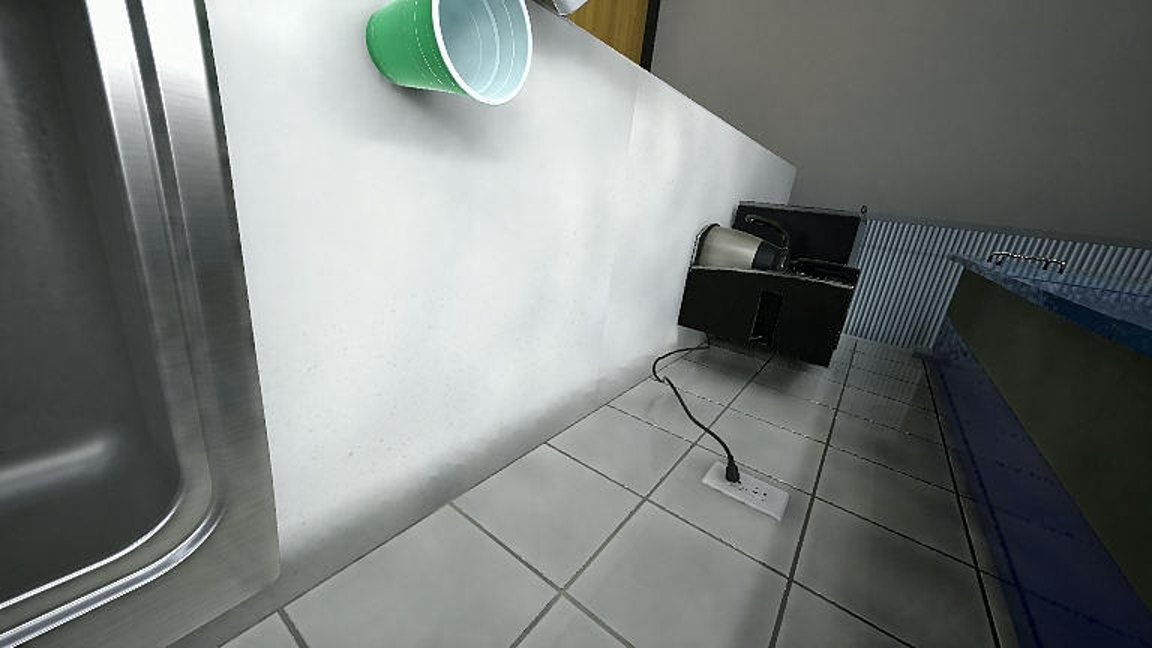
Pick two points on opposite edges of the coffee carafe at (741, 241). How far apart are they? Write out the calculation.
Actual span ≈ 20.5 cm
Edges: (705, 239), (788, 245)
Apparent span = √((788 − 705)² + (245 − 239)²) = 83 px
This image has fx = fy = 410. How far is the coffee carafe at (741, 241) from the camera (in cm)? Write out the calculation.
Distance = focal length × actual span / apparent span = 410 × 20.5 / 83 = 101.3 cm
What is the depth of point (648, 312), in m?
0.942
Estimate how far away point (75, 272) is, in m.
0.324
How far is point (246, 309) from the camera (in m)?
0.321
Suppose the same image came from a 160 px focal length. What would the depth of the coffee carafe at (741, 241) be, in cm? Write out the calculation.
Distance = focal length × actual span / apparent span = 160 × 20.5 / 83 = 39.5 cm
